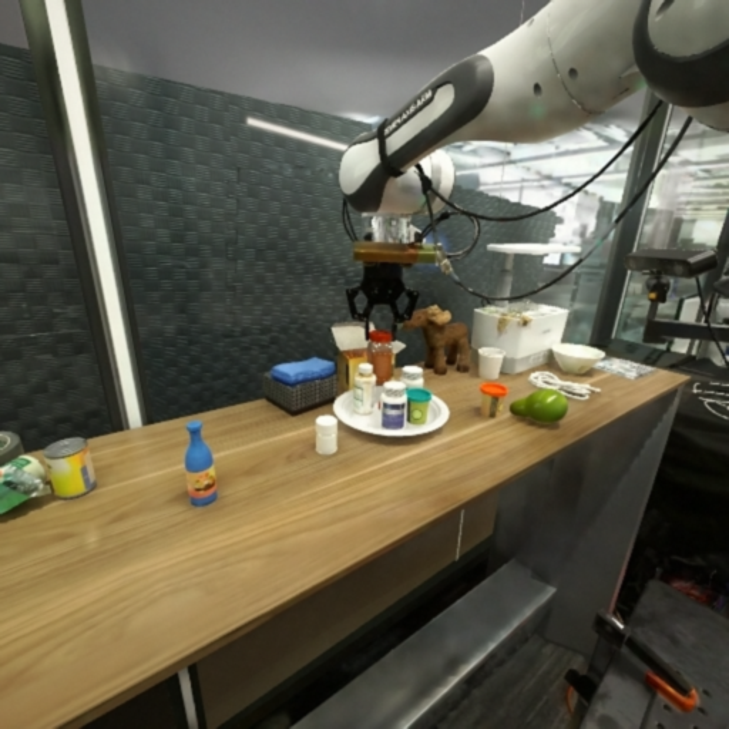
- Check if the white bottle seen at (389, 413) is closer to camera than the blue bottle seen at (201, 466).
- Nope.
- is the blue sponge seen at (316, 365) behind the surface at (605, 464) depth-wise
- Nope.
- What's the distance from my viewpoint to the brown moose plush seen at (430, 326)?
- Approx. 36.1 inches.
- the depth at the patterned box seen at (302, 399)?
- Approx. 28.4 inches.
- Quick one: depth of the surface at (222, 462)?
- Approx. 22.7 inches.
